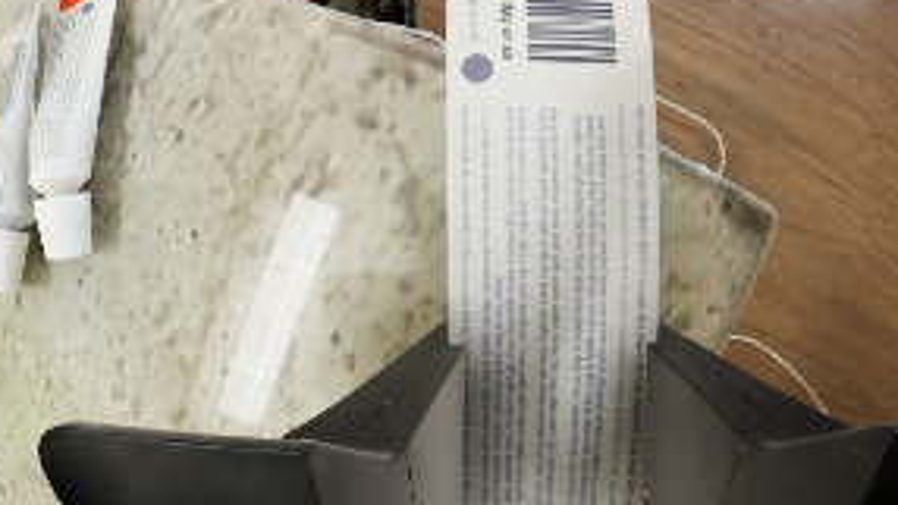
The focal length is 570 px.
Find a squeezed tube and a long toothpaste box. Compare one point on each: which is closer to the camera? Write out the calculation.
Squeezed tube: at (61, 120), depth: about 13.6 cm
Long toothpaste box: at (532, 14), depth: about 8.4 cm
Compare the depths: 8.4 < 13.6
Closer to the camera: long toothpaste box
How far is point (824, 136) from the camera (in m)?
0.92
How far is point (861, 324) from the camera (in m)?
0.95
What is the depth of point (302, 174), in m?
0.15
